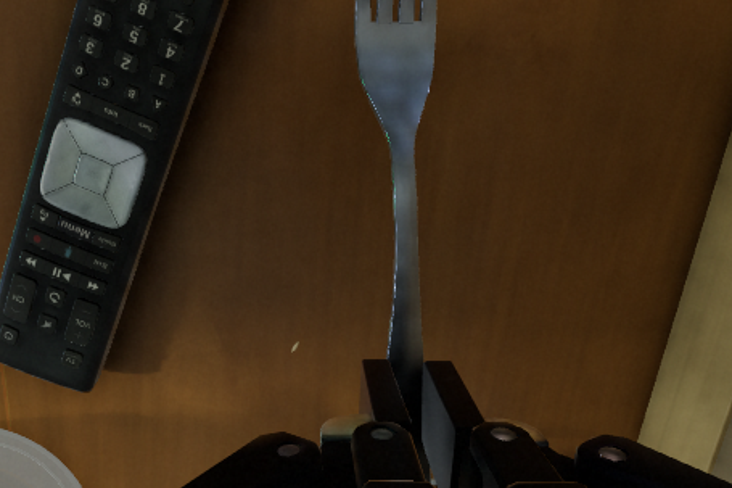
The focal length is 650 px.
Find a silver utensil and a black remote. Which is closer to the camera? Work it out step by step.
Silver utensil: pixel (378, 47), depth ≈ 17.5 cm
Black remote: pixel (110, 182), depth ≈ 24.2 cm
Comparison: 17.5 < 24.2
Closer to the camera: silver utensil
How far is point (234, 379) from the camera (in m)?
0.30
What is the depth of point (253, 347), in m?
0.29
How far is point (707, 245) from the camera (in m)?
0.26
